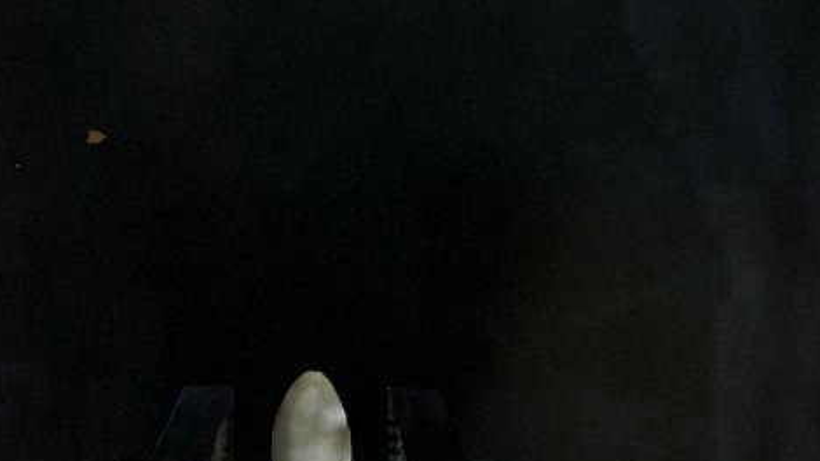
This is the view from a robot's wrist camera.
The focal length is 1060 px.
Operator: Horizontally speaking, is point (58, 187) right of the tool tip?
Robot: no
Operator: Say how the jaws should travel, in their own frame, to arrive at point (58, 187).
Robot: 3.9 cm left, 4.0 cm up and 0.7 cm forward
